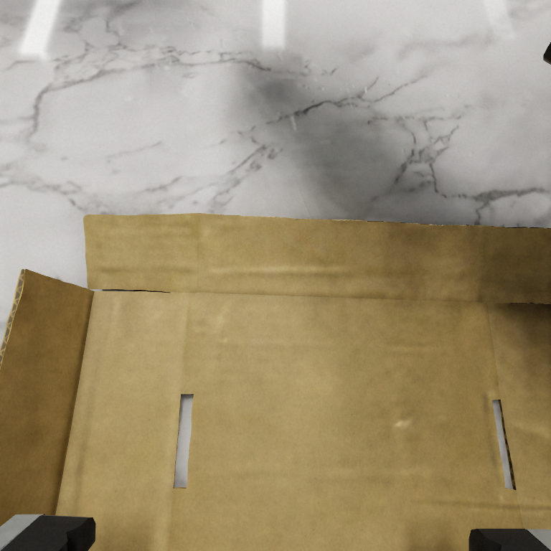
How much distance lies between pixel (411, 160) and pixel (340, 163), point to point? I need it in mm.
Approximately 32 mm.
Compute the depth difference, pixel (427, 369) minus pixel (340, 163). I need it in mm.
-36 mm, approximately.
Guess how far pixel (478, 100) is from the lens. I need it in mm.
I'd say 186 mm.
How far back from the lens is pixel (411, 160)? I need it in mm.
It's about 172 mm away.
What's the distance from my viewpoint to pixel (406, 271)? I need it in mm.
Looks like 141 mm.
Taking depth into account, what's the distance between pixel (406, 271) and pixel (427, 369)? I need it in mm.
Around 36 mm, point to point.
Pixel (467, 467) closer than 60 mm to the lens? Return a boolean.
false
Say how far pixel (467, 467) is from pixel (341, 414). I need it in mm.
Looks like 44 mm.
